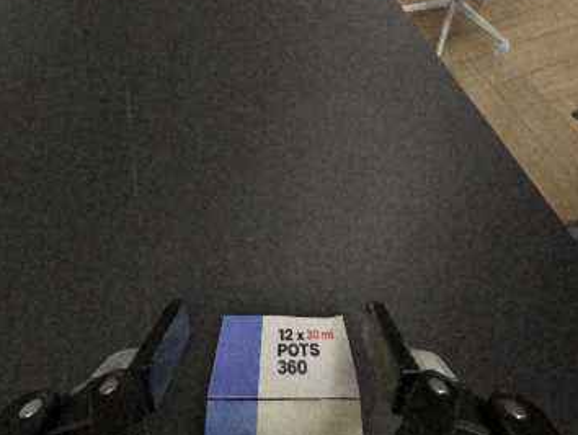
**What depth does the camera see the surface at x=56, y=20 at (cm)? Round it. Write numbers in words.**
twenty-five centimetres

**Checking: how far is the surface at x=271, y=133 from the surface at x=322, y=368 (cm)? Round it. Write numbers in words.**
seventeen centimetres

**Is the surface at x=322, y=368 at less than 5.3 centimetres from the camera? (Y/N)**
N

**Work out how far the surface at x=260, y=327 is from the surface at x=66, y=322. Use cm. Round it. Write numbers in words.**
thirteen centimetres

**Range to the surface at x=404, y=229 (cm)? Round it. Write numbers in words.**
nineteen centimetres

**How far off is the surface at x=271, y=133 from whoever took this picture (cm)? Round it. Write numbers in words.**
twenty-one centimetres

**the depth at the surface at x=66, y=322 (cm)? Round it. Write numbers in words.**
sixteen centimetres

**Report the depth value at the surface at x=260, y=327. Use cm. Round it. Write numbers in words.**
fifteen centimetres

